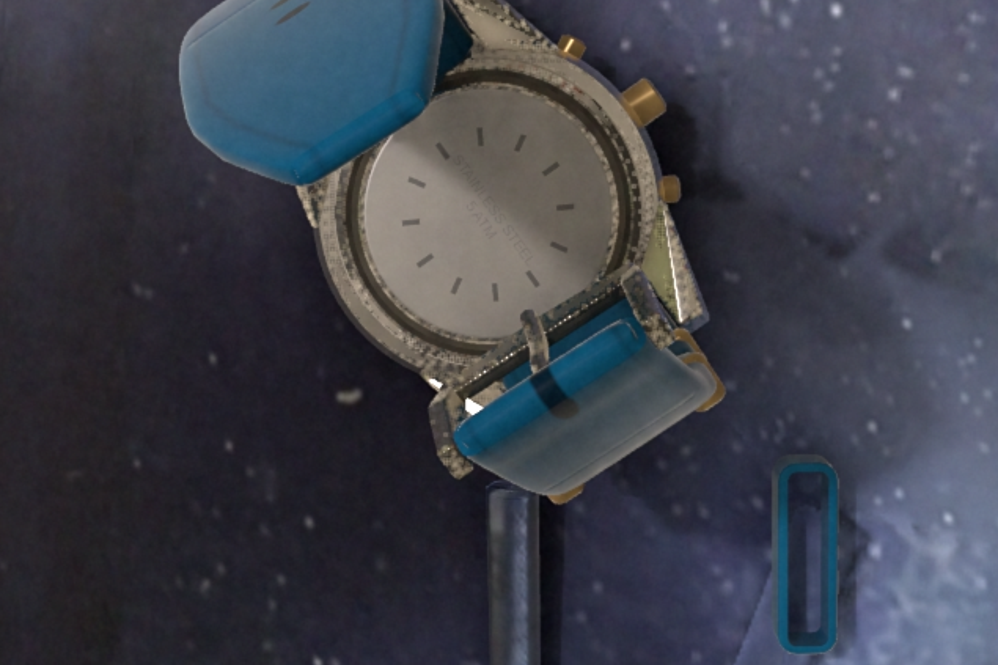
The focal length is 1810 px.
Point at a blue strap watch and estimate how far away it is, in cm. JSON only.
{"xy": [354, 52], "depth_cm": 14.6}
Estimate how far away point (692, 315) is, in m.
0.266
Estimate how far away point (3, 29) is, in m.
0.282
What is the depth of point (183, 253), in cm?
28.7
